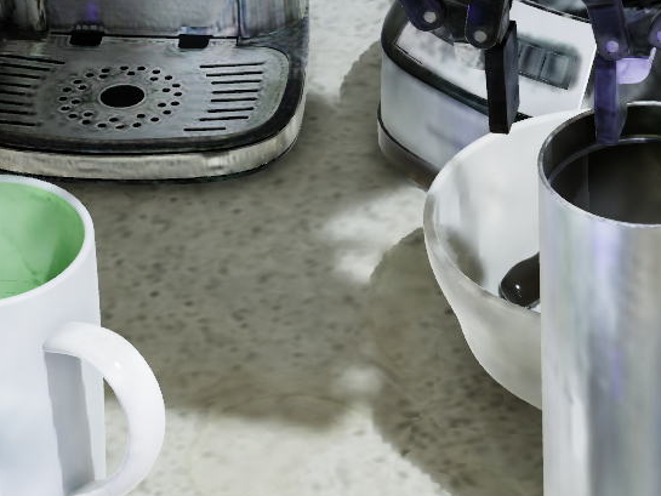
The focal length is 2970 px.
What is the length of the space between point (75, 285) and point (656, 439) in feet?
0.735

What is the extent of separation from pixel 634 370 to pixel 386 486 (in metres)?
0.174

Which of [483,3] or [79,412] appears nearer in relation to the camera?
[483,3]

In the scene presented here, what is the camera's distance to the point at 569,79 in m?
1.315

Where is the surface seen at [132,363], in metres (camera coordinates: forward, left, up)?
(1.092, 0.073, -0.042)

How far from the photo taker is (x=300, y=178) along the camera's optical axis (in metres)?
1.405

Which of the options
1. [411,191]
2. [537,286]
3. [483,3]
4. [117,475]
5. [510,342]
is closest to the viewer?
[483,3]

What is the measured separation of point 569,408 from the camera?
1114mm

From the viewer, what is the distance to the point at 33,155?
4.597 ft

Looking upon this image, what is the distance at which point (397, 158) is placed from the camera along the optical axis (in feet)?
4.593

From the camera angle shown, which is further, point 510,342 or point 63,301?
point 510,342

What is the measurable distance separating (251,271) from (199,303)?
3.3 cm

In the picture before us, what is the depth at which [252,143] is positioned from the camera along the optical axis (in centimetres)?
140.8

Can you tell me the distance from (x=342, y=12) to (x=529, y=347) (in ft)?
1.218

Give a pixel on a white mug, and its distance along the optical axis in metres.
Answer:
(15, 342), 1.102 metres

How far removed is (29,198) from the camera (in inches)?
45.49

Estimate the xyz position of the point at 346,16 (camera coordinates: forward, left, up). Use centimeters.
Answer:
(151.9, -0.8, 11.9)

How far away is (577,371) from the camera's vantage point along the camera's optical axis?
1.099m
